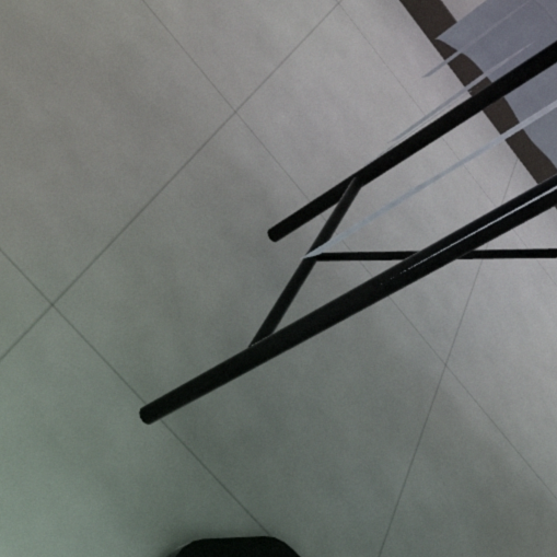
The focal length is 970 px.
Point (102,210) and point (530,301): which of them is farther from the lens? Point (530,301) is further.
How far away from the viewer does point (129,464) sit (feet)? It's 3.8 feet away.
Distance of point (488,257) relative to point (102,210) (feet)? That's roughly 1.7 feet.
